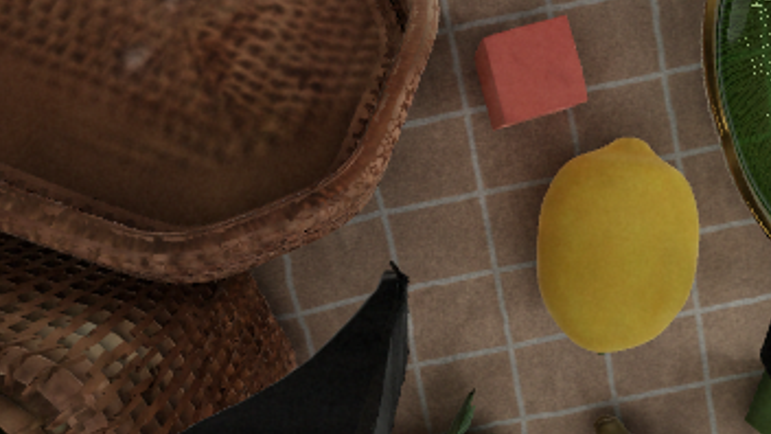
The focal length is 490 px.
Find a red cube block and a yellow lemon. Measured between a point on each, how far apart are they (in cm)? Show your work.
Red cube block: at (522, 55), depth ≈ 19.4 cm
Yellow lemon: at (647, 240), depth ≈ 17.5 cm
Gap in the image plane ≈ 8.3 cm
Depth gap = 19.4 - 17.5 = 1.9 cm
Straight-line distance = √(gap in the image plane² + depth gap²) = √(8.3² + 1.9²) = 8.5 cm
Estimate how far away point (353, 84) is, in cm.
19.0
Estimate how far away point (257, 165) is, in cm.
17.2
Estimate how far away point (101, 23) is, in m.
0.174
